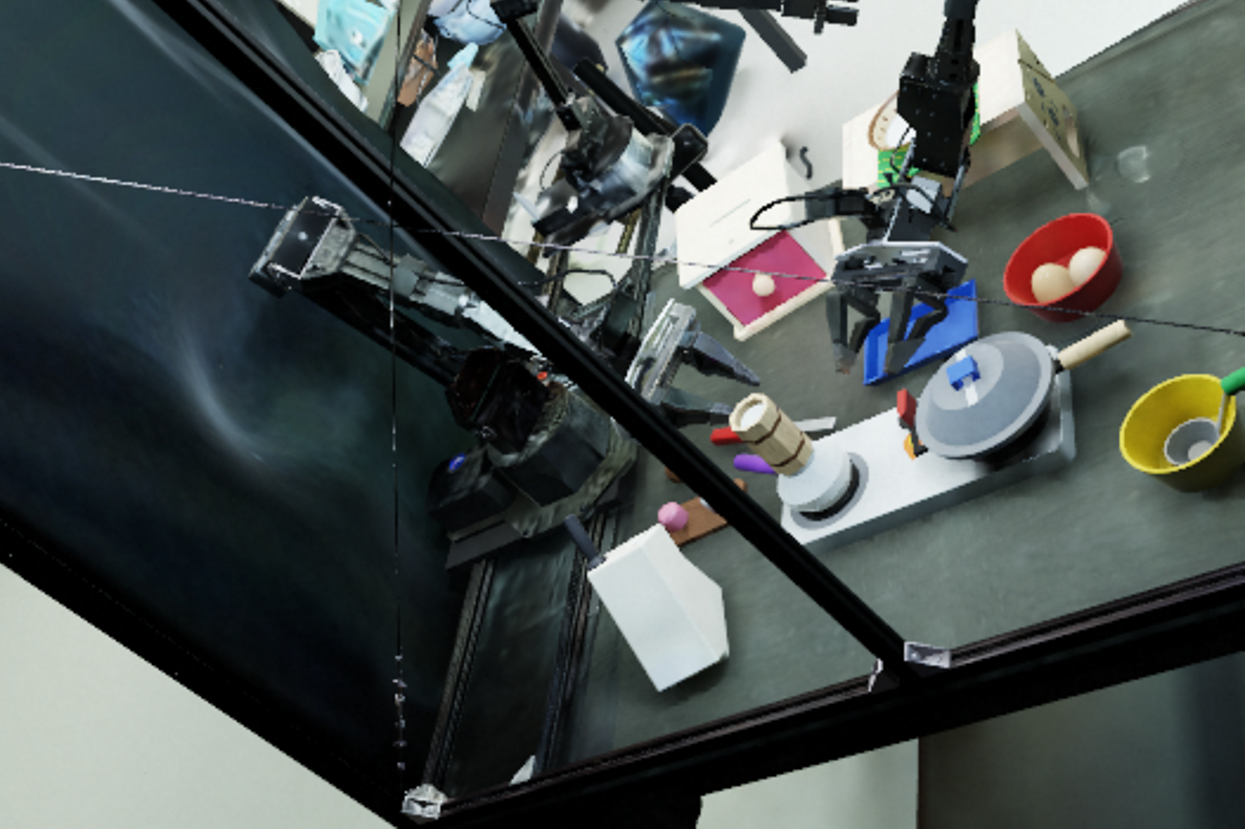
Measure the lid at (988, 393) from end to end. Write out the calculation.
Real size ≈ 13.8 cm
Edges: (930, 452), (1041, 341)
Size in the image = sqrt((1041 - 930)^2 + (452 - 341)^2) = 157 px
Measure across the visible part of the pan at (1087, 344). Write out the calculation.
Real size ≈ 7.0 cm
Edges: (1056, 365), (1128, 326)
Size in the image = sqrt((1128 - 1056)^2 + (365 - 326)^2) = 82 px
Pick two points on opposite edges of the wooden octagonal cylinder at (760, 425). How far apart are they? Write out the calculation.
Real size ≈ 8.4 cm
Edges: (738, 403), (802, 466)
Size in the image = sqrt((802 - 738)^2 + (466 - 403)^2) = 90 px
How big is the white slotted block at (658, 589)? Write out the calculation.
Real size ≈ 14.0 cm
Edges: (629, 542), (706, 667)
Size in the image = sqrt((706 - 629)^2 + (667 - 542)^2) = 147 px
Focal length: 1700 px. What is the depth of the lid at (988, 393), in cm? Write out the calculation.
Distance from the camera = focal length * real size / size in the image = 1700 * 13.8 / 157 = 149.4 cm
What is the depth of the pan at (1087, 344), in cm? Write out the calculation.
Distance from the camera = focal length * real size / size in the image = 1700 * 7.0 / 82 = 145.1 cm
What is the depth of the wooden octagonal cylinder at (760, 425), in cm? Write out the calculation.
Distance from the camera = focal length * real size / size in the image = 1700 * 8.4 / 90 = 158.7 cm
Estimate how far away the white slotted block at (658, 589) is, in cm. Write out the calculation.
Distance from the camera = focal length * real size / size in the image = 1700 * 14.0 / 147 = 161.9 cm
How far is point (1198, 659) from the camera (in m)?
1.39
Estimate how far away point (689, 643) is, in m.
1.63
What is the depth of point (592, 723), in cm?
174.0
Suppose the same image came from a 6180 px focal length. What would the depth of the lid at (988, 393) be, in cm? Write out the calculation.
Distance from the camera = focal length * real size / size in the image = 6180 * 13.8 / 157 = 543.2 cm
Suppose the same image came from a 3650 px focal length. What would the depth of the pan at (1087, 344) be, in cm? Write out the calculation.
Distance from the camera = focal length * real size / size in the image = 3650 * 7.0 / 82 = 311.6 cm
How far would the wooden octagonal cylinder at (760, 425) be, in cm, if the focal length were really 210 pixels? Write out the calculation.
Distance from the camera = focal length * real size / size in the image = 210 * 8.4 / 90 = 19.6 cm
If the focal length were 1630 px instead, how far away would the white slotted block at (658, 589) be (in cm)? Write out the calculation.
Distance from the camera = focal length * real size / size in the image = 1630 * 14.0 / 147 = 155.2 cm
